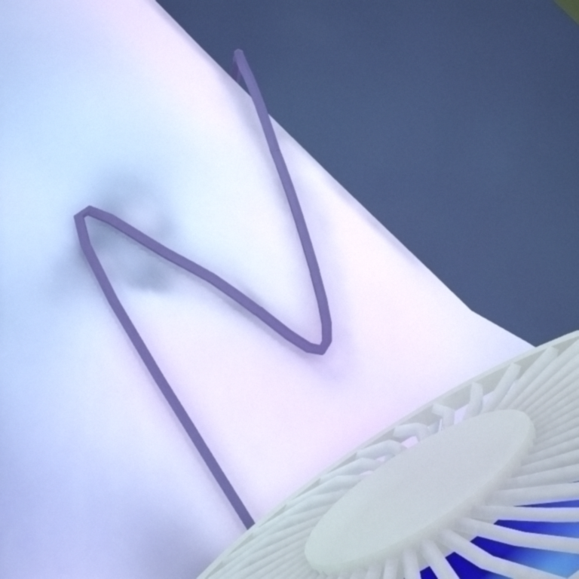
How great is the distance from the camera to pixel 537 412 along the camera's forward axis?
45.0 centimetres

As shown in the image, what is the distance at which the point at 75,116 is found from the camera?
0.583 metres

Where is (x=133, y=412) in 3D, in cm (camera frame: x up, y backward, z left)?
(-3.1, -55.6, 3.9)

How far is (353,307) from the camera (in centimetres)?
58.7

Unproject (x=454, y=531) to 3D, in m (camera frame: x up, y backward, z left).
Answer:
(-0.046, -0.420, -0.031)

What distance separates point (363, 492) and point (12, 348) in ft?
0.426

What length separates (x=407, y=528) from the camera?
422mm

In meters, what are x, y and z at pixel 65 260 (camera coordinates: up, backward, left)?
(0.007, -0.566, 0.057)

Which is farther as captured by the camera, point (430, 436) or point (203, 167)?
point (203, 167)

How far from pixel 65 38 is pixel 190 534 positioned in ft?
0.458

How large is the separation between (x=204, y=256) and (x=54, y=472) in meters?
0.073

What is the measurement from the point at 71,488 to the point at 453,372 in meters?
0.111

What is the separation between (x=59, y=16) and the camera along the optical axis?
0.592m

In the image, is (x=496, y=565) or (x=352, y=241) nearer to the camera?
(x=496, y=565)

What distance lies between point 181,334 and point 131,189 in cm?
4.2

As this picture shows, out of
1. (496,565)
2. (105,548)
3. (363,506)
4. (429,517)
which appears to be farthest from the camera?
(105,548)

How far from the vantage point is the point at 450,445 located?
1.486 ft

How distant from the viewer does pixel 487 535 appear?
40.7 centimetres

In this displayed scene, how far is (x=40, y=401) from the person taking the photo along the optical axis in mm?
549

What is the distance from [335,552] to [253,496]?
0.412 ft

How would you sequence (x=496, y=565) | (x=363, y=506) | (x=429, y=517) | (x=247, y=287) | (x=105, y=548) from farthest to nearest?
(x=247, y=287) > (x=105, y=548) > (x=363, y=506) > (x=429, y=517) > (x=496, y=565)

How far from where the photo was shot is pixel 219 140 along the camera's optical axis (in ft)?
1.947

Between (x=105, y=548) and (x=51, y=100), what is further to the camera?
(x=51, y=100)
